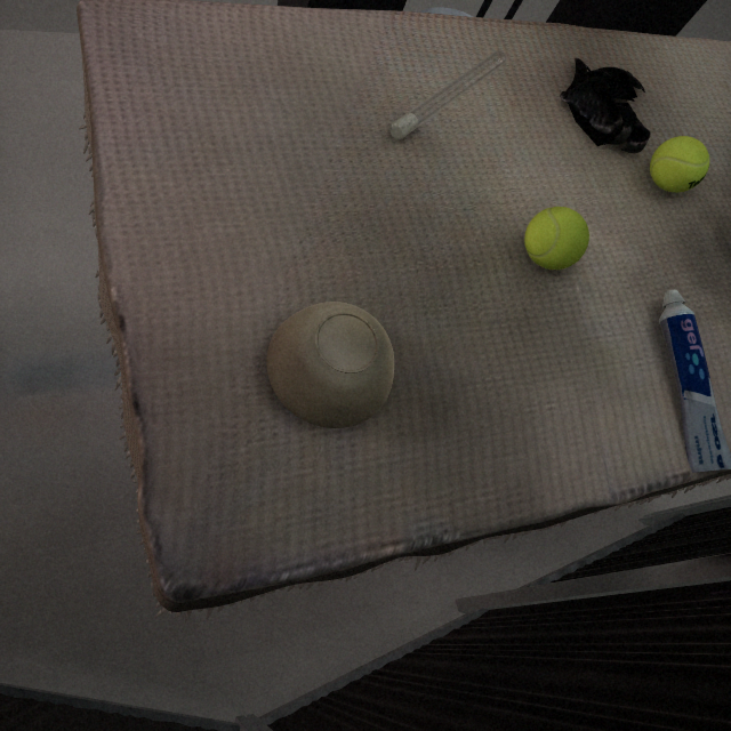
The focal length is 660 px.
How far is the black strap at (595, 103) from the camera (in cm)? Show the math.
True span ≈ 9.4 cm
Edge pixels: (559, 95), (636, 113)
Span in pixels = √((636 - 559)² + (113 - 95)²) = 79 px
Distance from the camera = focal length × true span / span in pixels = 660 × 9.4 / 79 = 78.5 cm
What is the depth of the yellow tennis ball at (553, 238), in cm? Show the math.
True span ≈ 6.4 cm
Edge pixels: (526, 249), (587, 226)
Span in pixels = √((587 - 526)² + (249 - 226)²) = 65 px
Distance from the camera = focal length × true span / span in pixels = 660 × 6.4 / 65 = 65.0 cm
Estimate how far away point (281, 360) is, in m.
0.562
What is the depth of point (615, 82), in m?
0.865
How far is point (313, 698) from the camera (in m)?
1.080
